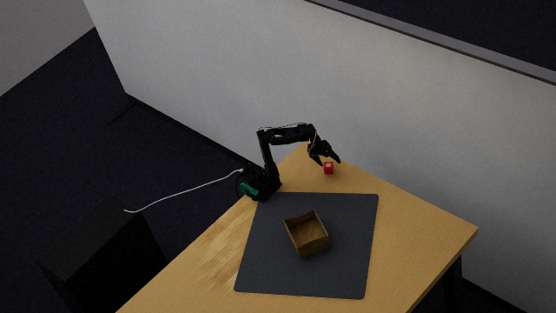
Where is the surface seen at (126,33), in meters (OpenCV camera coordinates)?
(-0.750, -0.608, 3.560)

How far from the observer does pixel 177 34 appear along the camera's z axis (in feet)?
10.421

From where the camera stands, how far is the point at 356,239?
2.181 m

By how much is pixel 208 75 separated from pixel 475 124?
141.5 cm

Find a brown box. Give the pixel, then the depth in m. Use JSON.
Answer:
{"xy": [314, 235], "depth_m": 2.224}

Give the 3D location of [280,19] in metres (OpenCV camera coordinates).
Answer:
(0.008, -0.484, 2.545)

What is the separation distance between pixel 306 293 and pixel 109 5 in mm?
2009

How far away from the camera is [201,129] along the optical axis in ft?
12.068

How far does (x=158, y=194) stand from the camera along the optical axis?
3.561 metres

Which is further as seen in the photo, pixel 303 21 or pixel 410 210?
pixel 303 21

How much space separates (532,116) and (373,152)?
77.8cm

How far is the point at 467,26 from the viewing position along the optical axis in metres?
3.993

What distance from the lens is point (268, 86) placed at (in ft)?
9.558

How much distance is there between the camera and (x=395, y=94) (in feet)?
7.732

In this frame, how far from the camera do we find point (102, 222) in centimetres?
294.0

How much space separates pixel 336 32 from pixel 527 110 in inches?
26.94

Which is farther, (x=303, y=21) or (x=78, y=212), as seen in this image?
(x=78, y=212)

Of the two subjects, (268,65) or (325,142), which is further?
(268,65)

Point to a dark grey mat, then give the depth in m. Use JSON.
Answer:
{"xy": [277, 252], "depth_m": 2.207}
